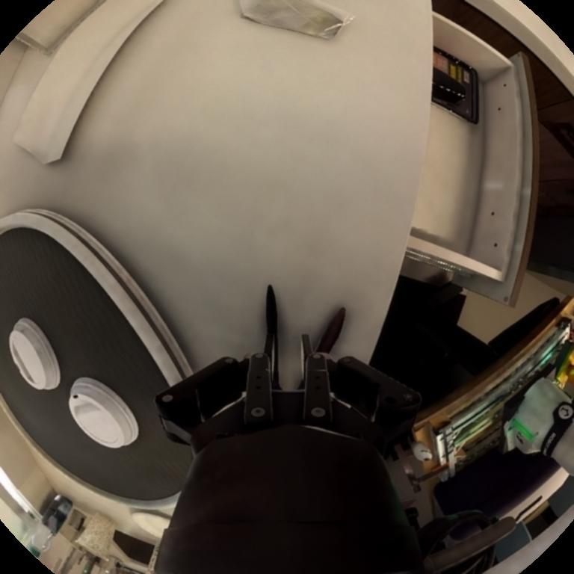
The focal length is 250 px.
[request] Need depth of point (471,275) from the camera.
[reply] 35.0 cm
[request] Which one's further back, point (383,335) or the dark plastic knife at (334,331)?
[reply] Point (383,335)
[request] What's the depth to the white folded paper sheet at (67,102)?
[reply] 15.0 cm
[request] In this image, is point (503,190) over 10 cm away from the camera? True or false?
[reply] True
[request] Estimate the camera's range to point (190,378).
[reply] 12.5 cm
